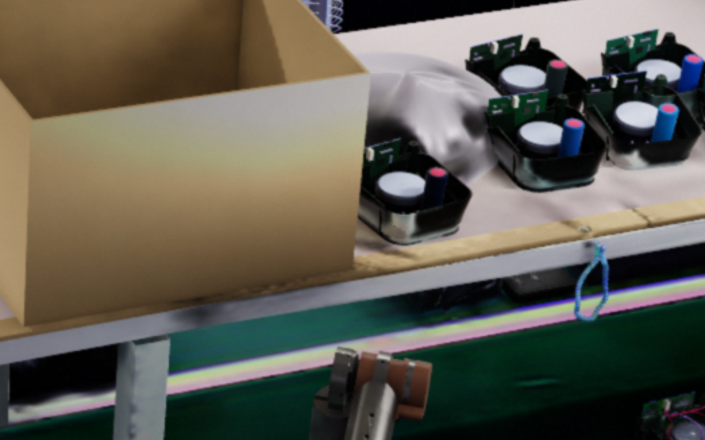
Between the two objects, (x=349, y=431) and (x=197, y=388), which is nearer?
(x=349, y=431)

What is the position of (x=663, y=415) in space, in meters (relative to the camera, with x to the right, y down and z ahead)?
(0.371, 0.233, 3.885)

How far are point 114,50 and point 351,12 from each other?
3.765ft

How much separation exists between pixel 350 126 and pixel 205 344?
0.829m

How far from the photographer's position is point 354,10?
4.572 m

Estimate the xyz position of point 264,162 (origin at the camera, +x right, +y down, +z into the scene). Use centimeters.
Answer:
(-8.8, -5.7, 324.0)

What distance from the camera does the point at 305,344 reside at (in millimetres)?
4048

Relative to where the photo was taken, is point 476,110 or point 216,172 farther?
point 476,110

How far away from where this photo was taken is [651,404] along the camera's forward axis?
387.4 cm

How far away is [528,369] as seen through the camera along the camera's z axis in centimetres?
404.0

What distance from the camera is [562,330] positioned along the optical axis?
4.125m

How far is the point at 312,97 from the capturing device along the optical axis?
3.225 metres

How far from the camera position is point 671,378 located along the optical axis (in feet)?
13.282

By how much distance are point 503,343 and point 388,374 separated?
877mm

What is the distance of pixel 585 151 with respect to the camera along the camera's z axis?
358.2 centimetres

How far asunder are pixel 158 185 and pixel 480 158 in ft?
1.579

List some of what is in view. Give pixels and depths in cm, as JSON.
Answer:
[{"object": "black electronic component", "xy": [397, 212], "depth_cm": 342.6}, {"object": "cardboard carton", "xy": [106, 189], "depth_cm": 317.5}]
